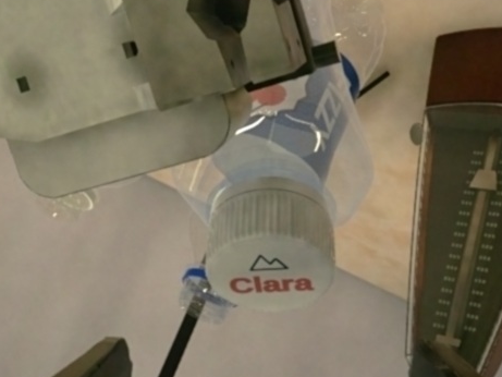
Can I get the width of the white bottle cap seen at <258, 252> in centimetres? Answer in JSON. Answer: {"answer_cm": 2.9}
distance from camera to the white bottle cap seen at <258, 252> in centimetres? Answer in JSON. Answer: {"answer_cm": 15.1}
